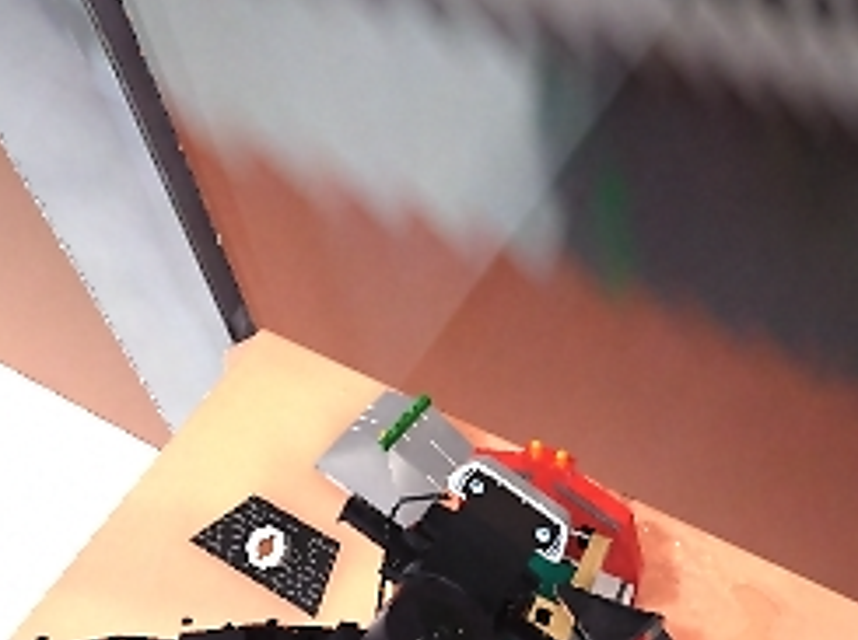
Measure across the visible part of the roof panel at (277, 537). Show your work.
Actual size ≈ 7.0 cm
Edges: (252, 579), (292, 514)
Apparent size = √((292 - 252)² + (579 - 514)²) = 76 px
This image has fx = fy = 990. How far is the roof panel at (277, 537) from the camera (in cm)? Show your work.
Distance = focal length · actual size / apparent size = 990 · 7.0 / 76 = 91.2 cm
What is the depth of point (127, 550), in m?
0.939
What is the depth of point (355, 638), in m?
0.497
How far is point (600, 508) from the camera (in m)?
0.737
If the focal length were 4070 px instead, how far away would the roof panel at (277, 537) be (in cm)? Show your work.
Distance = focal length · actual size / apparent size = 4070 · 7.0 / 76 = 374.9 cm
